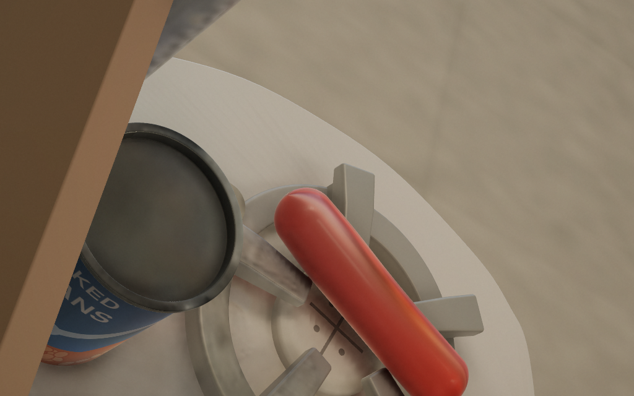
quick q: the toy hot dog near (360, 284) under 110 centimeters from the cam? (Y/N)
Y

Guess how far the surface at (41, 216) is from the lens. (in centimeters) Digits only.
18.9

Which is closer to the camera if you compare the surface at (21, 298) and the surface at (431, 225)?
surface at (21, 298)

